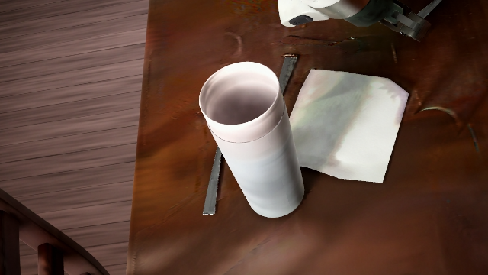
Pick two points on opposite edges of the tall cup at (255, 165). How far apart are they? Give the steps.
True span ≈ 7.7 cm
Opposite edges: (233, 174), (296, 150)
Span in pixels = sqrt((296 - 233)^2 + (174 - 150)^2) = 67 px
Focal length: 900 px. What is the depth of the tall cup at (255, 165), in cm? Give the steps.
Distance from the camera = focal length * true span / span in pixels = 900 * 7.7 / 67 = 103.4 cm
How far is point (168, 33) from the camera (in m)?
1.34
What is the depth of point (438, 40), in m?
1.21
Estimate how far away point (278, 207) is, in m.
1.08
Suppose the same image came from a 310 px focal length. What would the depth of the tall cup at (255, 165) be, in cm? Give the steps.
Distance from the camera = focal length * true span / span in pixels = 310 * 7.7 / 67 = 35.6 cm
